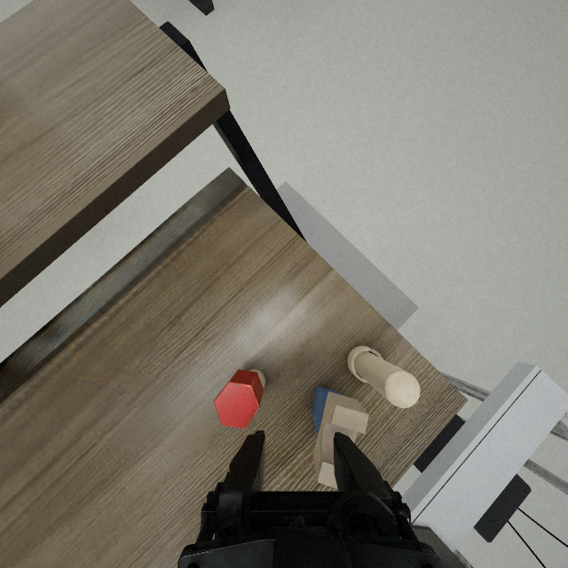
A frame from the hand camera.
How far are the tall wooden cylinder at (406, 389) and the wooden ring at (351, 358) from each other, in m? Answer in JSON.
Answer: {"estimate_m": 0.078}
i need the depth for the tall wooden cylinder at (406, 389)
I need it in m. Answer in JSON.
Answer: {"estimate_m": 0.164}
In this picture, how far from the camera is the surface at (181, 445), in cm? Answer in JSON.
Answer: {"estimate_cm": 24.2}
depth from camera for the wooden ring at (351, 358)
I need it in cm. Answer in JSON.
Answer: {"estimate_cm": 23.9}
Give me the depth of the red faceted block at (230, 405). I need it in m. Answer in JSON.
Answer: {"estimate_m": 0.182}
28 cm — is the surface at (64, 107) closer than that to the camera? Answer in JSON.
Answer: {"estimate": true}
